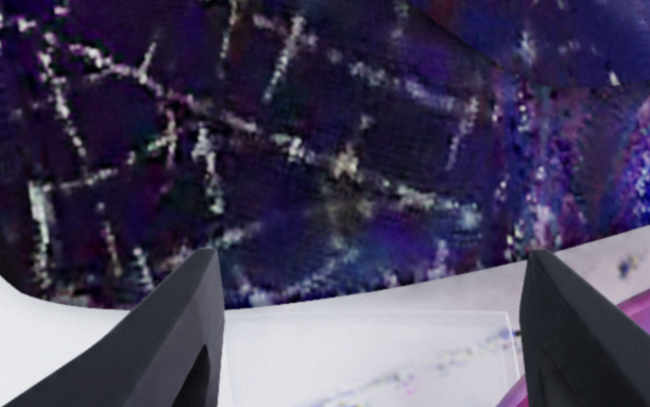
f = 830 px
camera-to-transparent rectangular sheet at pixel x=323, y=377 distance: 247 millimeters.
point x=549, y=269 depth estimate: 113 millimeters.
point x=534, y=174 range from camera: 228 millimeters.
point x=131, y=123 camera depth: 238 millimeters.
the transparent rectangular sheet at pixel x=323, y=377 → point x=549, y=269 length: 144 millimeters.
distance from camera to point x=517, y=82: 226 millimeters.
